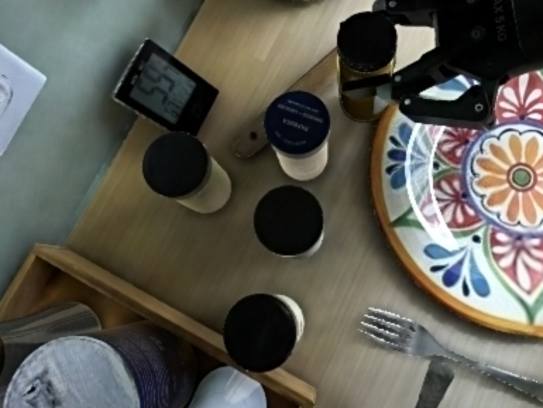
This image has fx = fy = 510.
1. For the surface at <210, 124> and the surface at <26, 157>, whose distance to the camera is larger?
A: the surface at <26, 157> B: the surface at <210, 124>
B
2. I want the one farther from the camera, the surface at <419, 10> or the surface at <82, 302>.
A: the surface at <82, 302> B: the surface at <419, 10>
A
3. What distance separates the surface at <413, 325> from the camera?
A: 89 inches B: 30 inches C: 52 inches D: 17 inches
D
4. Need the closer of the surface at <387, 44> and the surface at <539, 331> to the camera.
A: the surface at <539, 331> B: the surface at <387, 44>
B
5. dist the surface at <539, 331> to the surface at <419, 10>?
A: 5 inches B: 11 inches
B
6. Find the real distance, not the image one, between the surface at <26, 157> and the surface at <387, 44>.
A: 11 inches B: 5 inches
A
